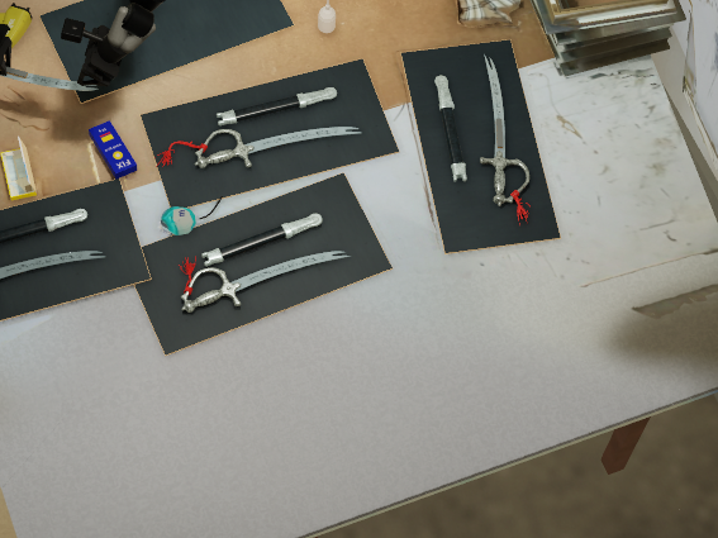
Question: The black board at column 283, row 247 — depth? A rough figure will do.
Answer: 3.9 m

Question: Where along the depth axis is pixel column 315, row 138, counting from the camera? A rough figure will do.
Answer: 4.0 m

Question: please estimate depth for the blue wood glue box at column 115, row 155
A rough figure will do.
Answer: 3.9 m

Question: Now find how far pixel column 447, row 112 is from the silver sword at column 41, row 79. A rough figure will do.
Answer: 0.9 m

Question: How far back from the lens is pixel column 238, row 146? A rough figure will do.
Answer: 4.0 m

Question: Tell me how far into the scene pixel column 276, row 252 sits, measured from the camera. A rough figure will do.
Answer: 3.9 m

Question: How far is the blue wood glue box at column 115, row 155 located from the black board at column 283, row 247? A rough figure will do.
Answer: 0.4 m

